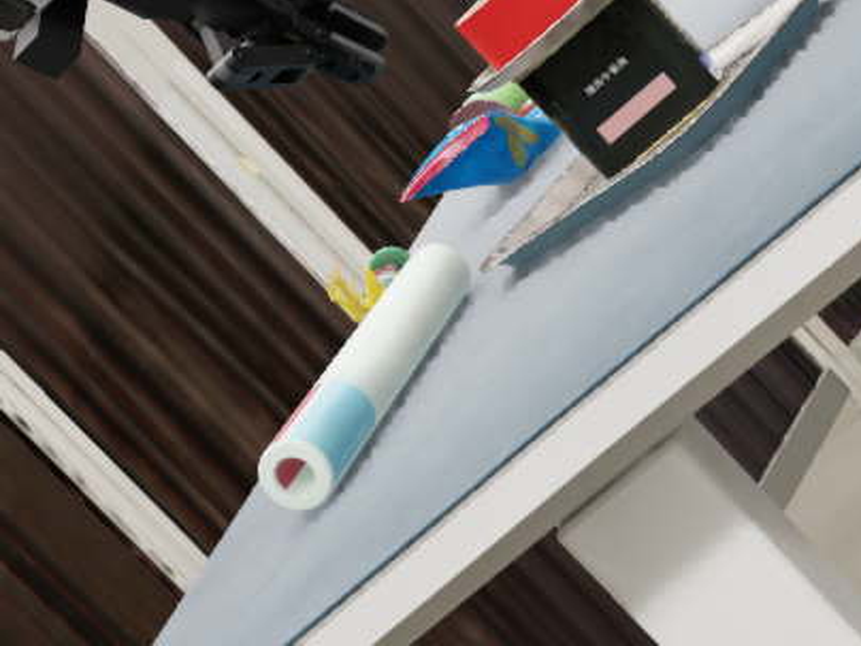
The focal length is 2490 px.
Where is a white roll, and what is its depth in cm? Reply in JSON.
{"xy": [314, 446], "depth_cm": 138.8}
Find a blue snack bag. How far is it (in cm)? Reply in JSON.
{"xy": [495, 156], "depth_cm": 194.9}
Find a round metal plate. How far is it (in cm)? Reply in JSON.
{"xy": [497, 79], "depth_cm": 147.9}
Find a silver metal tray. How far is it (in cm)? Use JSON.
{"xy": [527, 241], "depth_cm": 150.5}
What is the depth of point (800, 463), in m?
2.88
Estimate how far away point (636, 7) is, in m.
1.50
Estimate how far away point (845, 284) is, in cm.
116.5
